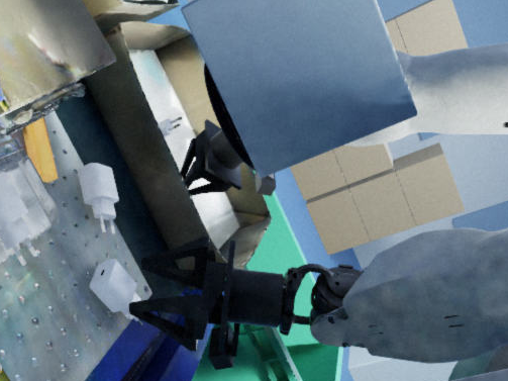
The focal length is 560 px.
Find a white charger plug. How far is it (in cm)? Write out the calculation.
Location: (122, 285)
Endpoints: (107, 306), (135, 282)
Size in the image = √((135 − 107)² + (306 − 282)²) = 37 px
Real size ≈ 4.1 cm
Depth = focal length × real size ÷ size in the image = 560 × 4.1 ÷ 37 = 62.1 cm
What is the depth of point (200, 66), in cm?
92.7
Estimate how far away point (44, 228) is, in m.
0.549
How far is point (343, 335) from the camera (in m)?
0.542
